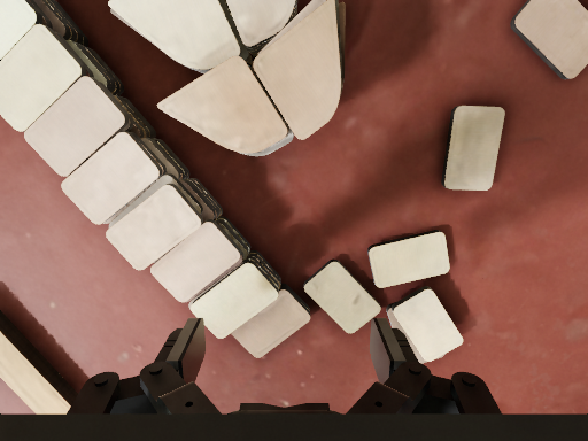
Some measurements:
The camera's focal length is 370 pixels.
quick q: the beige wedge at [308, 98] farther from cam than the spot at [388, 216]? -> No.
Need depth of the spot at [131, 369] from the camera. Give it in centimetres. Tell me briefly. -> The spot at [131, 369] sits about 25.7 cm away.
Depth of the spot at [0, 233] from the viewer, in centimetres? Tell me briefly. -> 23.1 cm.
Could you estimate how far the spot at [315, 129] is from the camera, in centimetres? Tell me briefly. -> 17.1 cm or so.
